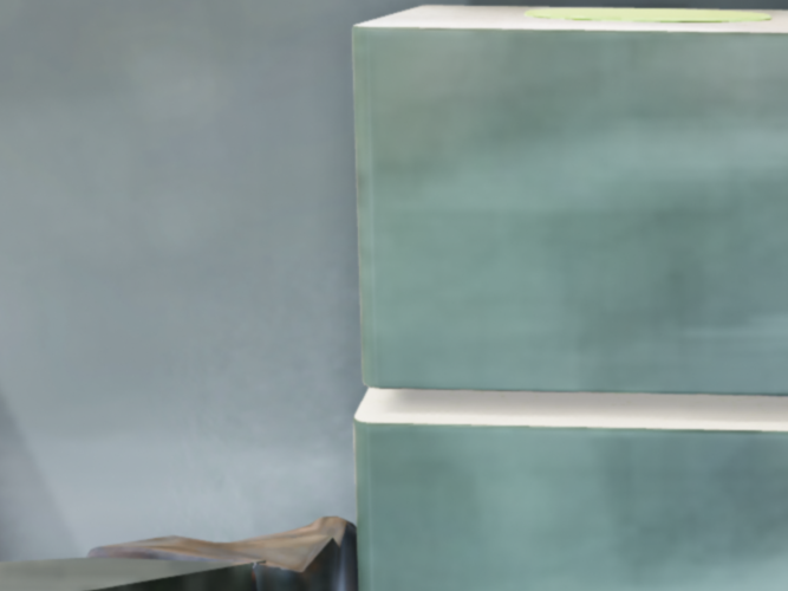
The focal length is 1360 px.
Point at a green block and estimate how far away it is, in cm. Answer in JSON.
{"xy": [660, 135], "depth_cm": 7.9}
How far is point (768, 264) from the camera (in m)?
0.081
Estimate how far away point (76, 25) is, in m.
0.118
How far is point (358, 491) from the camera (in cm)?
8.6
